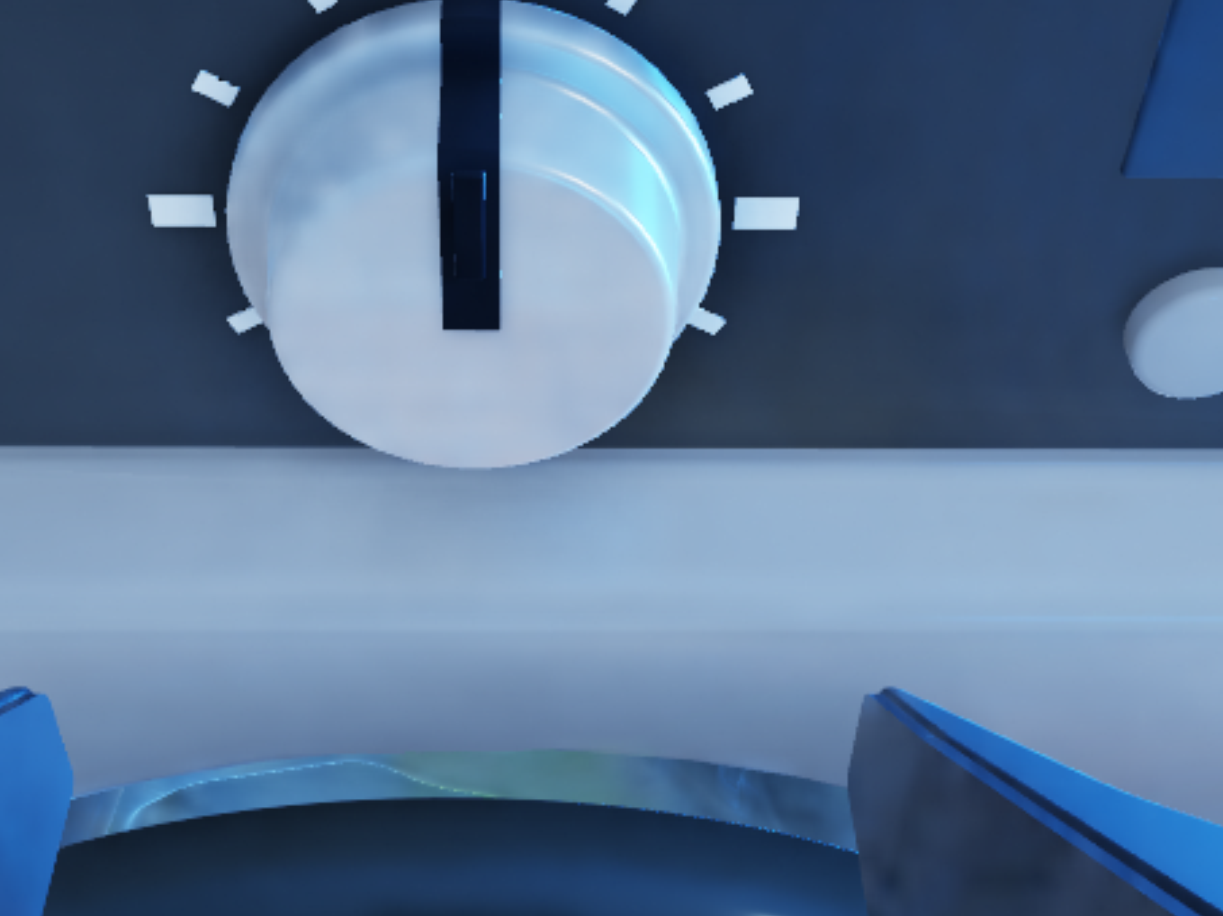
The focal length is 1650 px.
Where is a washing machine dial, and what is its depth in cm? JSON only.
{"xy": [395, 209], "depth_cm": 14.8}
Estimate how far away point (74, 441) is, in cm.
19.4
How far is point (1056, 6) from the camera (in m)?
0.156
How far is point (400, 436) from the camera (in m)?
0.168
